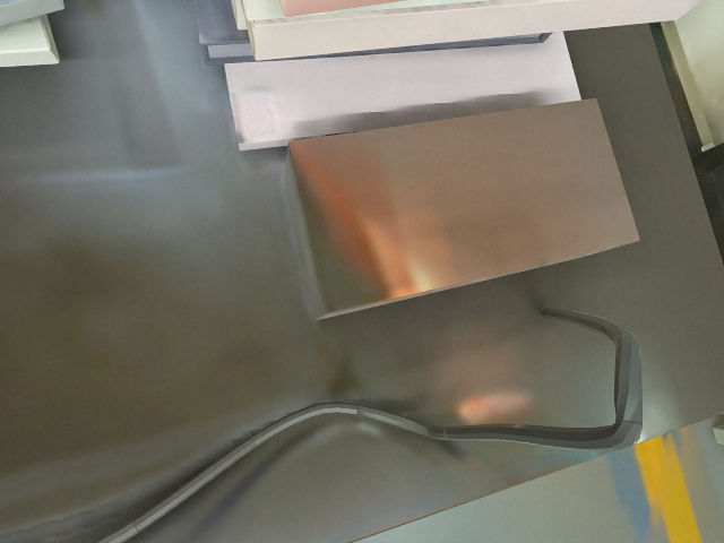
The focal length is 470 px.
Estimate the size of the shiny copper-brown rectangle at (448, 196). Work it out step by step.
Real size ~ 16.0 cm
Edges: (295, 232), (615, 158)
Size in pixels = sqrt((615 - 295)**2 + (232 - 158)**2) = 328 px
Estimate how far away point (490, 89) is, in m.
0.268
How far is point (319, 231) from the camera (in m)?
0.193
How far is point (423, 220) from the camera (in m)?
0.203
